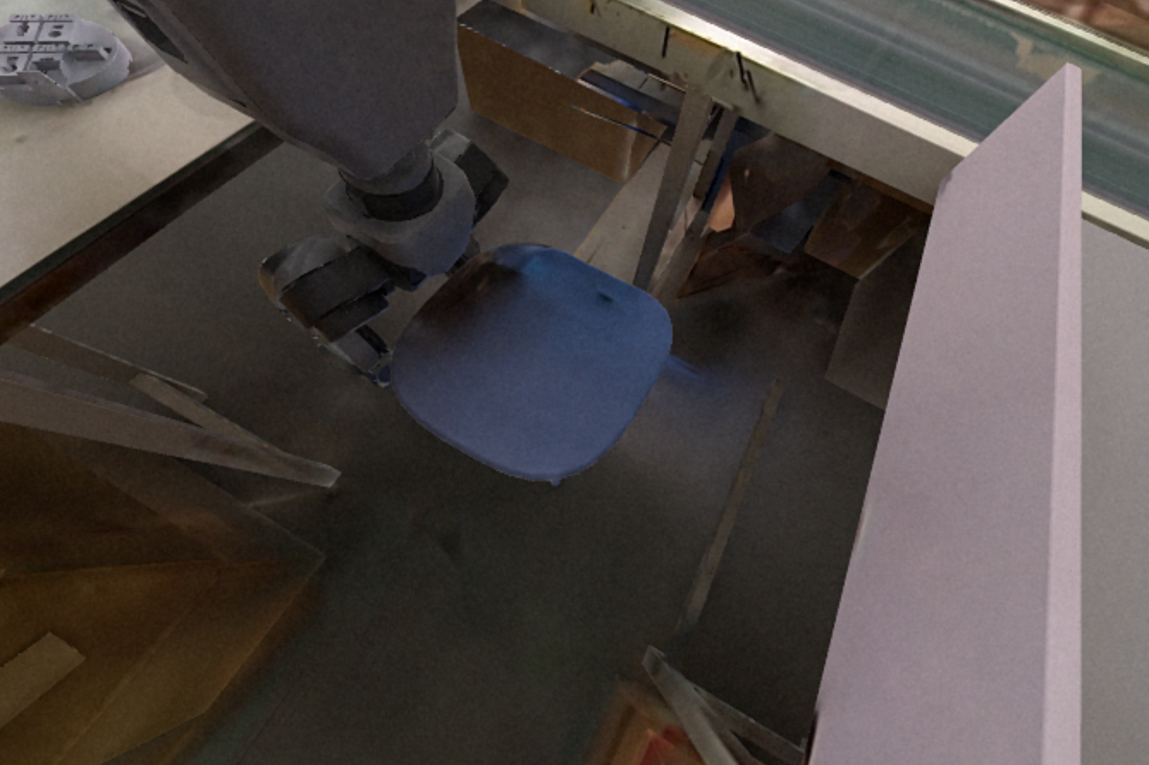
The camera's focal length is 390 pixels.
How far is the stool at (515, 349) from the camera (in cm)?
65.7
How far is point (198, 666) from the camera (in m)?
0.683
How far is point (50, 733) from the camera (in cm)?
50.1
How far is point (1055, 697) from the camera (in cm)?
16.8
